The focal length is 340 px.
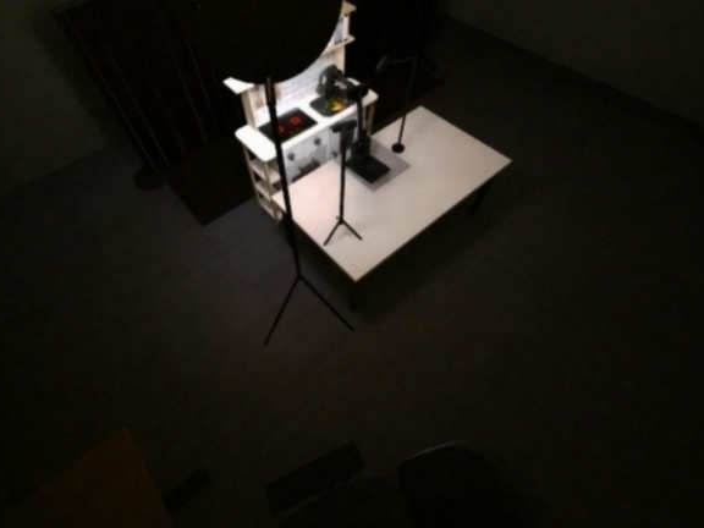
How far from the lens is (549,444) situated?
5.278ft

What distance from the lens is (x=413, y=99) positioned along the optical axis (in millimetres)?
2885

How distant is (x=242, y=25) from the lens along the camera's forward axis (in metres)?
0.713

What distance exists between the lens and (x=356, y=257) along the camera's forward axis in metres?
1.550

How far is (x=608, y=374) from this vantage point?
70.48 inches

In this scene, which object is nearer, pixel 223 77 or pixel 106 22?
pixel 106 22

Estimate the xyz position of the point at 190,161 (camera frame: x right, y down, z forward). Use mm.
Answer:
(-1191, -749, 2414)

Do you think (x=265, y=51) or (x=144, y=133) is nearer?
(x=265, y=51)

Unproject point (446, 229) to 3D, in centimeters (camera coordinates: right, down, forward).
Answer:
(57.6, -21.7, 220.7)

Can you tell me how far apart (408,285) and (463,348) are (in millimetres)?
431

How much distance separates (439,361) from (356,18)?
8.538 feet

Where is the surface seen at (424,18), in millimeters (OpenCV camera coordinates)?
(567, -1961, 2826)

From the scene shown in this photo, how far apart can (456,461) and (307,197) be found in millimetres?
1335

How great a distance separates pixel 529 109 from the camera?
2.869 m

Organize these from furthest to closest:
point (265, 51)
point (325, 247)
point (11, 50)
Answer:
point (11, 50)
point (325, 247)
point (265, 51)

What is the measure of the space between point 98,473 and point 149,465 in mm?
760

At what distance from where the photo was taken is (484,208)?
2.309 meters

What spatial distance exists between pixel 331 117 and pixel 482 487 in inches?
68.64

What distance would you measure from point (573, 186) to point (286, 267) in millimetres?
1970

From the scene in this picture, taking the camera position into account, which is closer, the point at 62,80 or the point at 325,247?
the point at 325,247

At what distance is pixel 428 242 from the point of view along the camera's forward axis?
2.146 m

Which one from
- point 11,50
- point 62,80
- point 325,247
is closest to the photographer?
point 325,247

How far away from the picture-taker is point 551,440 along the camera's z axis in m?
1.617
